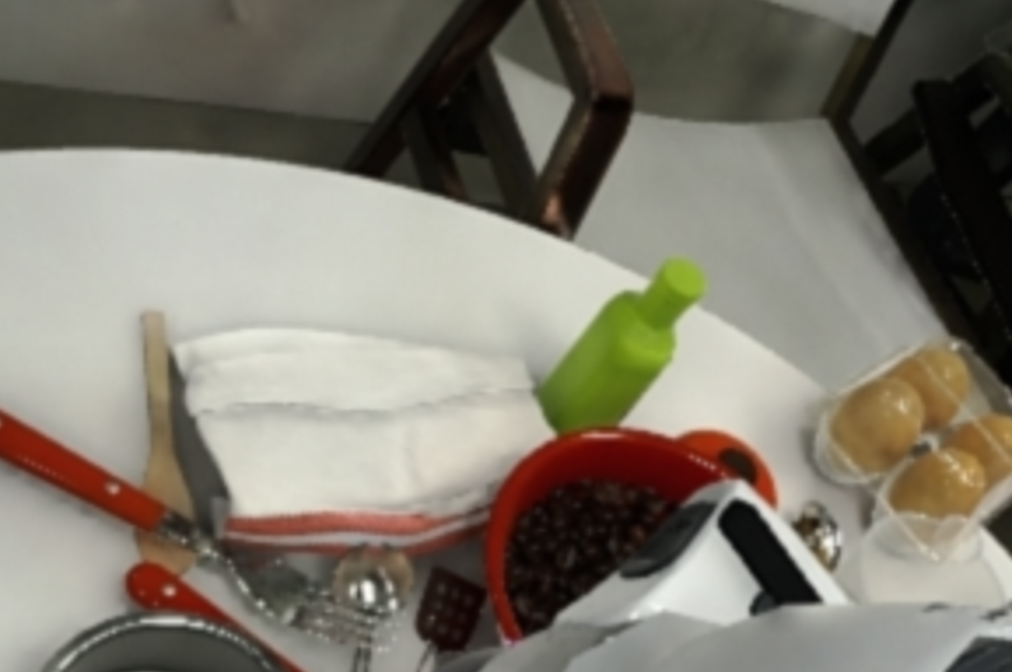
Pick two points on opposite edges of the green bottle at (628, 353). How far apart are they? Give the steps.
Actual size ≈ 4.1 cm
Edge pixels: (590, 322), (657, 376)
Size in the image = sqrt((657 - 590)^2 + (376 - 322)^2) = 86 px
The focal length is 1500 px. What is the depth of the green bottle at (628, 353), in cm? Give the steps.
Distance = focal length * actual size / size in the image = 1500 * 4.1 / 86 = 71.5 cm
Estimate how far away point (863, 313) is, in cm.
143.5
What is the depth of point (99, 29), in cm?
146.4
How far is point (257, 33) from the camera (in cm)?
152.9
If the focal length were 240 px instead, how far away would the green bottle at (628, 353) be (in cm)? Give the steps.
Distance = focal length * actual size / size in the image = 240 * 4.1 / 86 = 11.4 cm
